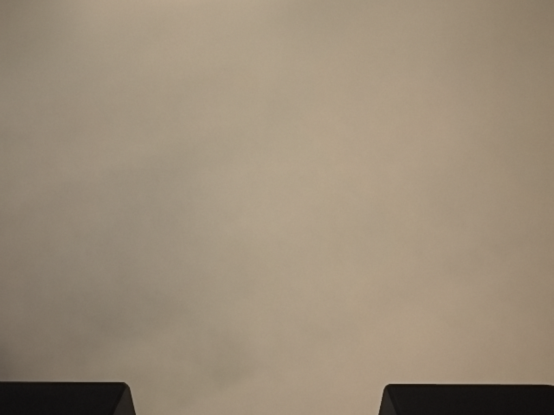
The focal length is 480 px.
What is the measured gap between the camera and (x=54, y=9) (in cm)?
42.6

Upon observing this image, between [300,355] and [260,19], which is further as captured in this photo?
[260,19]

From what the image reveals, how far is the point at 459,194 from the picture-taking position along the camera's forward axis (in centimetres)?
37.0

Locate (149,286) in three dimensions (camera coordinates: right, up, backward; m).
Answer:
(-0.091, -0.057, -0.341)

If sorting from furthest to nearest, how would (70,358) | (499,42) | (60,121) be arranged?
1. (499,42)
2. (60,121)
3. (70,358)

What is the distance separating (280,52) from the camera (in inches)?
16.28

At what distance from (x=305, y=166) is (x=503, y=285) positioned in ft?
0.56

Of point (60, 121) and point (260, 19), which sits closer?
point (60, 121)

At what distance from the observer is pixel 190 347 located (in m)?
0.33

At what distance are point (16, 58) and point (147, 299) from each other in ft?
0.80

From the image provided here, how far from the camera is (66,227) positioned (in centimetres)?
35.5

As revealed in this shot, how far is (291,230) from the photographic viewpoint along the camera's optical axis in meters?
0.36

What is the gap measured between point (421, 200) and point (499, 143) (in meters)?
0.08

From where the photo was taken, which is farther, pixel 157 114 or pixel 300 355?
pixel 157 114

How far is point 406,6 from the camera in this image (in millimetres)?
433

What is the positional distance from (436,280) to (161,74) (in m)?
0.28

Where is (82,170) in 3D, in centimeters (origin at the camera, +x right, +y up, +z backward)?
(-15.1, 2.9, -37.2)

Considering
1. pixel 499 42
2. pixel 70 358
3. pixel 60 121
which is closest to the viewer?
pixel 70 358

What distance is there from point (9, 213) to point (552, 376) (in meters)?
0.41

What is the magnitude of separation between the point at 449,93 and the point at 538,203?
114mm

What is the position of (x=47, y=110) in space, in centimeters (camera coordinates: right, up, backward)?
(-18.8, 7.9, -39.0)

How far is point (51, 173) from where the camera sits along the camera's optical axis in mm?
371

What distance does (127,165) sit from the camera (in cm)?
37.4
